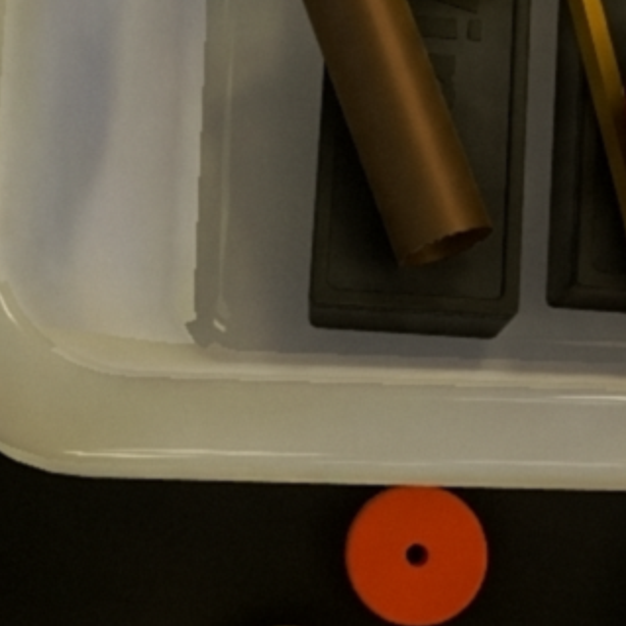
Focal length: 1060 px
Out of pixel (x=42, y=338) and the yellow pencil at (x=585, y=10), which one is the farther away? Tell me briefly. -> That would be the yellow pencil at (x=585, y=10).
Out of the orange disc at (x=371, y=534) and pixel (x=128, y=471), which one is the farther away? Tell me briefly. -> That would be the orange disc at (x=371, y=534).
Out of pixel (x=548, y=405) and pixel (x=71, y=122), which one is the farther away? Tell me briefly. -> That would be pixel (x=71, y=122).
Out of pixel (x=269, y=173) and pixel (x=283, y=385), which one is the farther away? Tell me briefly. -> That would be pixel (x=269, y=173).
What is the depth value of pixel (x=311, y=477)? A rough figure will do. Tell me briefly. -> Somewhere near 6 in.
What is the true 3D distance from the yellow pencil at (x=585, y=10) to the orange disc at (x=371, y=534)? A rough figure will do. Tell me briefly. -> Roughly 5 in in a straight line.
